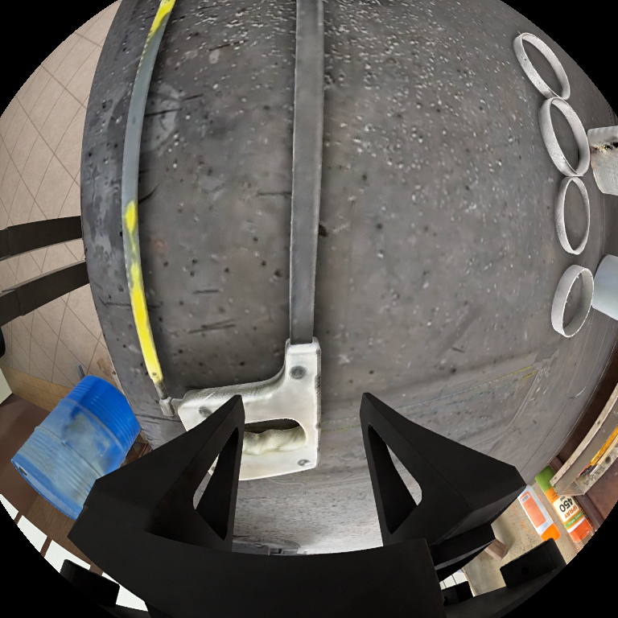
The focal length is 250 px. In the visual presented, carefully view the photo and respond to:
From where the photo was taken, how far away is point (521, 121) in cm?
10.6

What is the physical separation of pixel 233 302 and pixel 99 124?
174 mm

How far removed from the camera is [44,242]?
23.9 centimetres

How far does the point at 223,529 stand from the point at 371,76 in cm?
23.7

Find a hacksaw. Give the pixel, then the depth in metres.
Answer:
(279,445), 0.173 metres

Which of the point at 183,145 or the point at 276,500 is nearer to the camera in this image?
the point at 183,145

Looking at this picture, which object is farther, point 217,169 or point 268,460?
point 268,460

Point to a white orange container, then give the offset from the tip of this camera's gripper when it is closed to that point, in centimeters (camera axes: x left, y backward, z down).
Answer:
[525, 492], offset (-54.6, -22.5, 41.5)

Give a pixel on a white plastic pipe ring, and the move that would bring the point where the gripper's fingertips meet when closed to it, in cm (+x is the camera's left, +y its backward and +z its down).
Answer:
[558,311], offset (-24.2, -4.6, -4.2)

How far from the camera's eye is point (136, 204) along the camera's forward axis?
0.377 ft

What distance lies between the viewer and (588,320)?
176mm

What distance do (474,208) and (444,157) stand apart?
0.04m

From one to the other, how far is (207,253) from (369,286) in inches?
3.99

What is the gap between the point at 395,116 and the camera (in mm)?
114

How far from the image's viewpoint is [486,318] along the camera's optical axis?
6.44 inches

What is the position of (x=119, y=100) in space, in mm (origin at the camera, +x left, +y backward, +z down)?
(133, -95, -146)

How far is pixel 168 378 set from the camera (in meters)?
0.17

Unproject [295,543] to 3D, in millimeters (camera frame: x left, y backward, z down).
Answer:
(24, -315, 428)

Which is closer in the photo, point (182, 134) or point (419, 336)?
point (182, 134)

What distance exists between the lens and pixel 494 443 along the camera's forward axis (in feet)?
0.76
